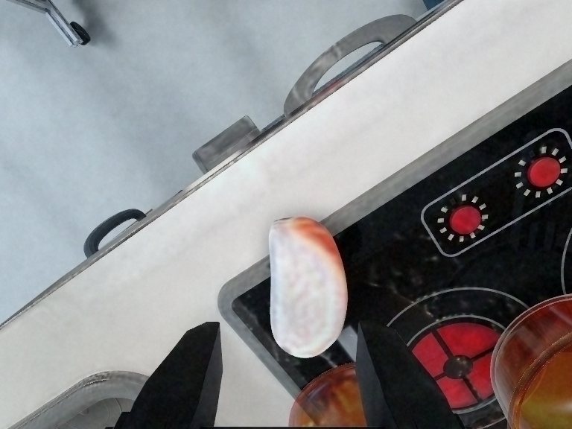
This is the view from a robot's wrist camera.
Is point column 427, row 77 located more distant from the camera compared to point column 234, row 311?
Nope
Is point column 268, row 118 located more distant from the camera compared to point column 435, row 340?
Yep
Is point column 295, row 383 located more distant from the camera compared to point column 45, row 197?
Nope
